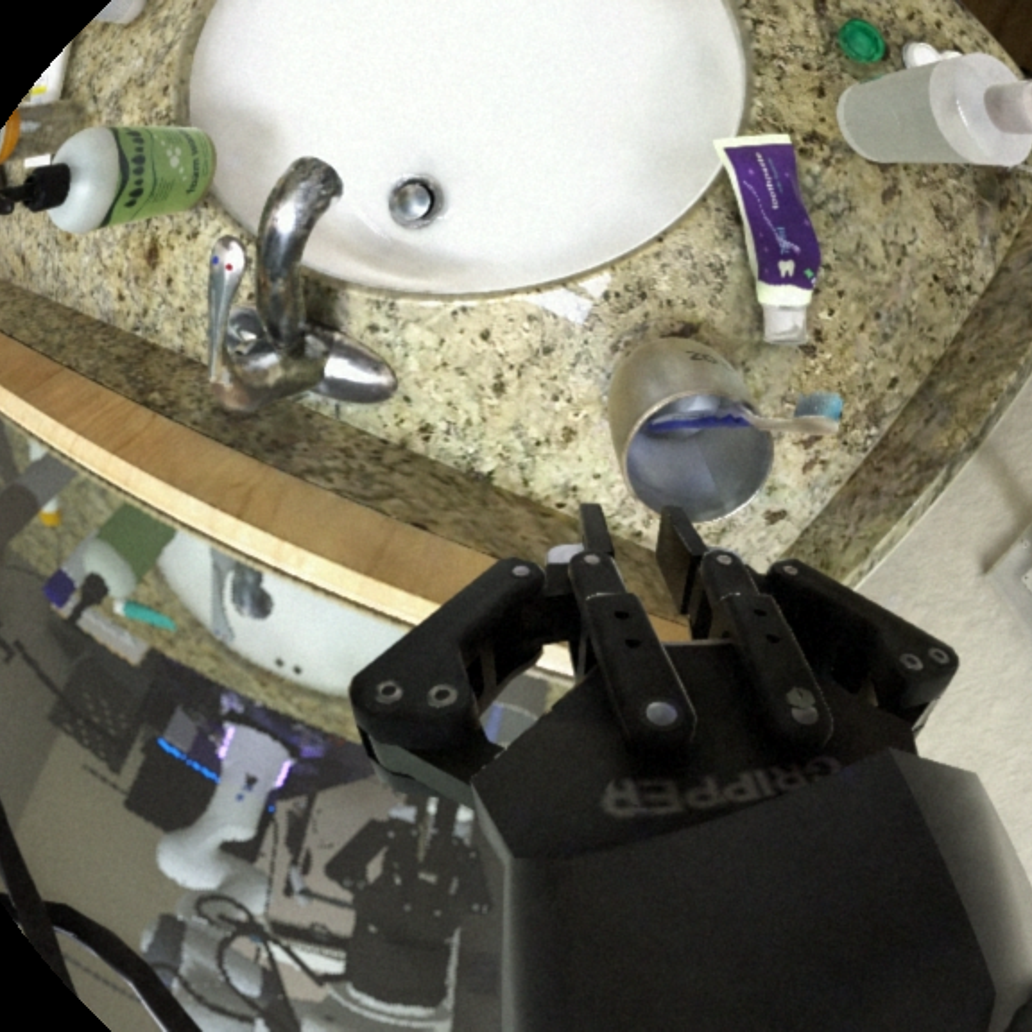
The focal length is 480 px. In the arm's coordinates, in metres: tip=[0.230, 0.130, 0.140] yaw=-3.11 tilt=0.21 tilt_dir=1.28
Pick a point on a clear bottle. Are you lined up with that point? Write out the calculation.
Clear bottle: at (921, 110)
Where the gripper would land: (607, 366)
Gap right in the image ≈ 0.130 m
Gap up in the image ≈ 0.195 m
Image right, in the arm's axes = (cos(yaw), sin(yaw)) = (cos(-3.11), sin(-3.11)) = (-1.000, -0.032)
Image up, in the arm's axes = (-sin(yaw), cos(yaw)) = (0.032, -1.000)
Move = gap right × image right + gap up × image up = 0.130 × (-1.000, -0.032) + 0.195 × (0.032, -1.000) = (-0.124, -0.199) m
Goal = tip + move = (0.230, 0.130) + (-0.124, -0.199) = (0.106, -0.069) m
Distance to move = √((-0.124)² + (-0.199)²) = 0.234 m
Lined up (within 0.02 m)? 0.234 ≥ 0.02, so no
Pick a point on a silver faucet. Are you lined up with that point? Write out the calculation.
Silver faucet: at (278, 323)
Where the gripper would land: (607, 366)
Gap right in the image ≈ -0.205 m
Gap up in the image ≈ 0.043 m
Image right, in the arm's axes = (cos(yaw), sin(yaw)) = (cos(-3.11), sin(-3.11)) = (-1.000, -0.032)
Image up, in the arm's axes = (-sin(yaw), cos(yaw)) = (0.032, -1.000)
Move = gap right × image right + gap up × image up = -0.205 × (-1.000, -0.032) + 0.043 × (0.032, -1.000) = (0.206, -0.036) m
Goal = tip + move = (0.230, 0.130) + (0.206, -0.036) = (0.436, 0.094) m
Distance to move = √(0.206² + (-0.036)²) = 0.209 m
Lined up (within 0.02 m)? 0.209 ≥ 0.02, so no
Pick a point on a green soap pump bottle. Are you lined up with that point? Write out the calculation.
Green soap pump bottle: at (165, 172)
Where the gripper would land: (607, 366)
Gap right in the image ≈ -0.289 m
Gap up in the image ≈ 0.159 m
Image right, in the arm's axes = (cos(yaw), sin(yaw)) = (cos(-3.11), sin(-3.11)) = (-1.000, -0.032)
Image up, in the arm's axes = (-sin(yaw), cos(yaw)) = (0.032, -1.000)
Move = gap right × image right + gap up × image up = -0.289 × (-1.000, -0.032) + 0.159 × (0.032, -1.000) = (0.294, -0.150) m
Goal = tip + move = (0.230, 0.130) + (0.294, -0.150) = (0.524, -0.020) m
Distance to move = √(0.294² + (-0.150)²) = 0.330 m
Lined up (within 0.02 m)? 0.330 ≥ 0.02, so no
